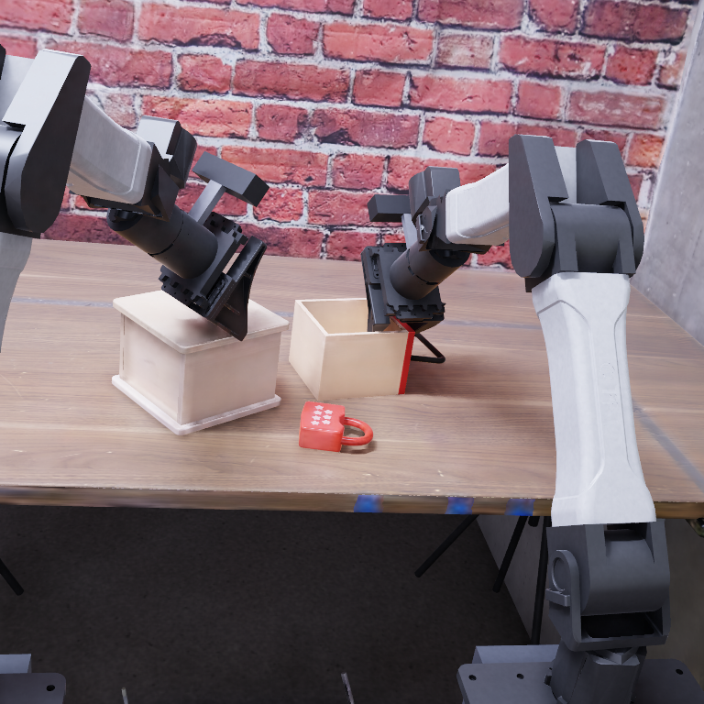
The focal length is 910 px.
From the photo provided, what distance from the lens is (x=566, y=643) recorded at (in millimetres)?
670

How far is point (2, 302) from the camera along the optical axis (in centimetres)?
59.1

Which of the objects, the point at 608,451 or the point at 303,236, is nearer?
the point at 608,451

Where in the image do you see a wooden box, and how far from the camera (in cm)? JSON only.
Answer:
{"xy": [159, 371], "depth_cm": 102.9}

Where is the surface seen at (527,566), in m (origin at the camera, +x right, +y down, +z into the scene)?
(0.409, 0.501, 2.122)

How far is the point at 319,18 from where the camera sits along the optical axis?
1449 millimetres

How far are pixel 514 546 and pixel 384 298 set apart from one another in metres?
1.175

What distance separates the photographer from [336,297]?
1.464 metres

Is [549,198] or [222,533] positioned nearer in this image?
[549,198]

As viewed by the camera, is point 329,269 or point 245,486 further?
point 329,269

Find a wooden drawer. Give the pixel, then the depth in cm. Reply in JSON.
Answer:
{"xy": [331, 341], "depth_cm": 110.4}

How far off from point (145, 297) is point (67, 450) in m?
0.212

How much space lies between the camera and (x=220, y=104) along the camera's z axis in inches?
58.78

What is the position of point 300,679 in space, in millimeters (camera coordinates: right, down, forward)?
(-107, 675, 1875)

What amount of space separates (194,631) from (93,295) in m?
0.924

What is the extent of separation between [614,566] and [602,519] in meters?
0.035

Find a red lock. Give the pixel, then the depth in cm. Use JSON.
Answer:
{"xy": [323, 432], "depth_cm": 101.6}

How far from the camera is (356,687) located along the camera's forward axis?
73.78 inches

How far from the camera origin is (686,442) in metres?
1.161

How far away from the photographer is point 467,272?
1.661m
